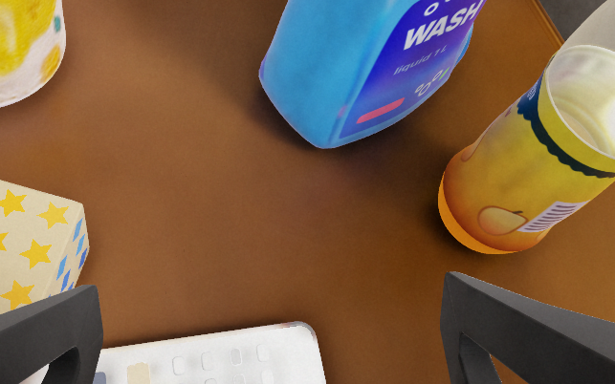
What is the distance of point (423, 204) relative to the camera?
0.375m

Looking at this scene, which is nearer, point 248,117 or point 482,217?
point 482,217

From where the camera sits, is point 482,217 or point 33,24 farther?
point 482,217

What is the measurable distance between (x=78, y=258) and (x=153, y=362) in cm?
6.1

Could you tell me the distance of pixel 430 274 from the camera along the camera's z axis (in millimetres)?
355

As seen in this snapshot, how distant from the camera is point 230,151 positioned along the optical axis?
358mm

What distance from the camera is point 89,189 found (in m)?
0.327

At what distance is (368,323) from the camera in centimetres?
33.3

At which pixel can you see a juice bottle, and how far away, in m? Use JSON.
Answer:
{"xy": [525, 179], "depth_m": 0.301}

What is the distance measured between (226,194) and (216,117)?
5.1 centimetres

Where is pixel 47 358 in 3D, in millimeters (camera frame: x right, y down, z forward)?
(-45, 29, 107)

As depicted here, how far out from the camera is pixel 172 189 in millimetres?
339

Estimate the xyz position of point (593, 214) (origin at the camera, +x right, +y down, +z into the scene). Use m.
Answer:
(0.183, 0.014, 0.404)

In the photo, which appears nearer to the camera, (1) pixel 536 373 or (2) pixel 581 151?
(1) pixel 536 373

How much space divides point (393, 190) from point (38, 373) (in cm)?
21.4

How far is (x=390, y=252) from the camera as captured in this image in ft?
1.165

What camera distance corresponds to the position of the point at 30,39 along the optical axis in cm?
29.8

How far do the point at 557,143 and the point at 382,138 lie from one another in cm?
13.0
